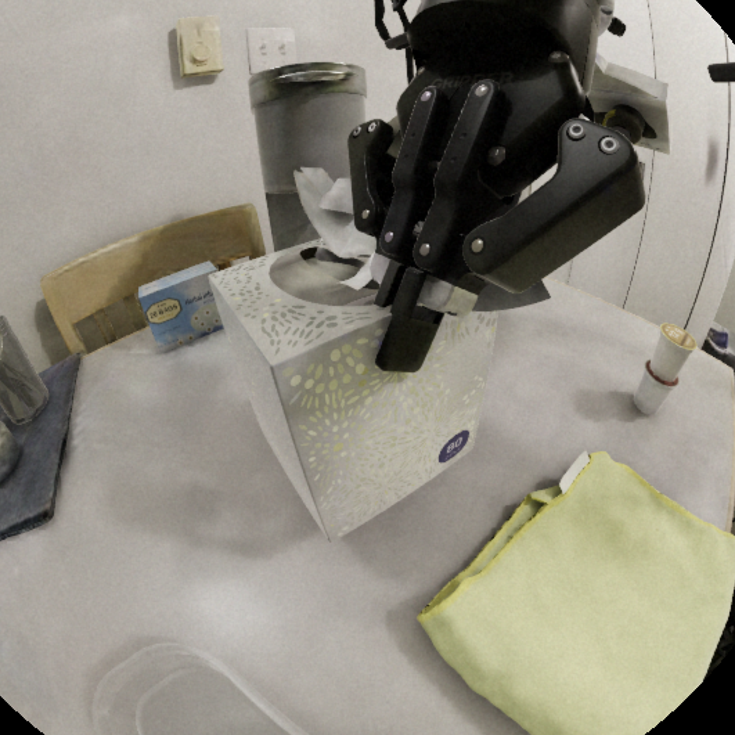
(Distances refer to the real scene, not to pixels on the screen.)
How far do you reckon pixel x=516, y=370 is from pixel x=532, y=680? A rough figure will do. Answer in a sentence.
A straight line from pixel x=516, y=370 to pixel x=532, y=680 would be 31 cm long.

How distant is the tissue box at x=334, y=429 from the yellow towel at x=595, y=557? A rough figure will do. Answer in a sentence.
The yellow towel at x=595, y=557 and the tissue box at x=334, y=429 are 22 cm apart.

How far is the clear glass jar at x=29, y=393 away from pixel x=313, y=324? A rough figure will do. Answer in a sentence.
Going straight from the clear glass jar at x=29, y=393 to pixel x=313, y=324 covers 45 cm.

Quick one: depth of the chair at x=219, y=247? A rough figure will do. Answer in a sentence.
The camera sees the chair at x=219, y=247 at a depth of 55 cm.

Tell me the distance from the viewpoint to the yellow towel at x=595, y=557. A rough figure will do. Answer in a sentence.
The distance between the lens and the yellow towel at x=595, y=557 is 18 cm.

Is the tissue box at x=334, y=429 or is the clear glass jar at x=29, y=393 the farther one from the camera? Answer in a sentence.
Between the tissue box at x=334, y=429 and the clear glass jar at x=29, y=393, the object deeper in the scene is the clear glass jar.

